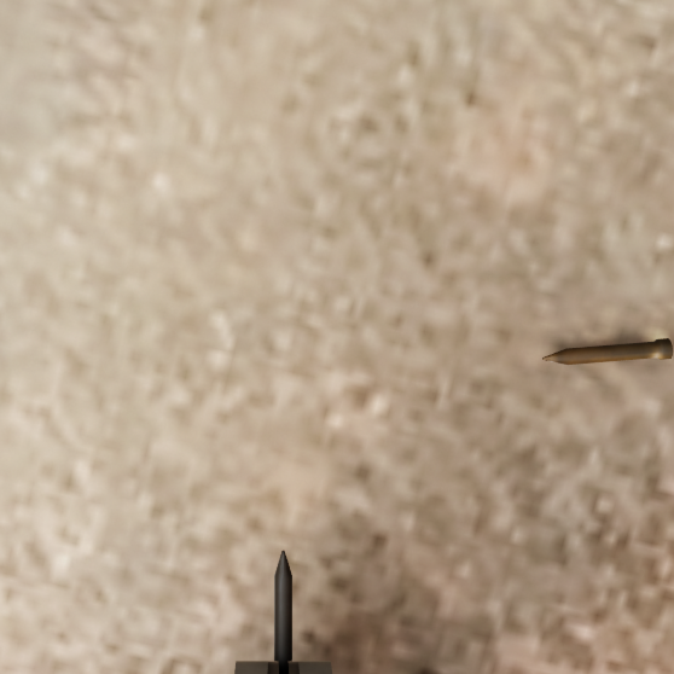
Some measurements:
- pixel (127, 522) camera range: 174 mm.
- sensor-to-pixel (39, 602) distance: 175 mm.
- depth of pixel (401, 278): 170 mm.
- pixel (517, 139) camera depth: 167 mm.
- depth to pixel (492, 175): 168 mm.
